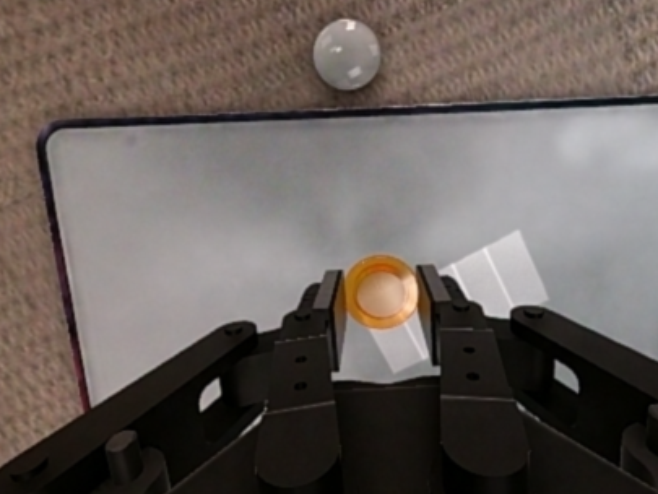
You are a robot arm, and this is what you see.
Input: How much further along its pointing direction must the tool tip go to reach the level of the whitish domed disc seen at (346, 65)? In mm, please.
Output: About 34 mm
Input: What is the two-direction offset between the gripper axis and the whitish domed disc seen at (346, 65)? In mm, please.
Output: 14 mm to the left, then 90 mm up
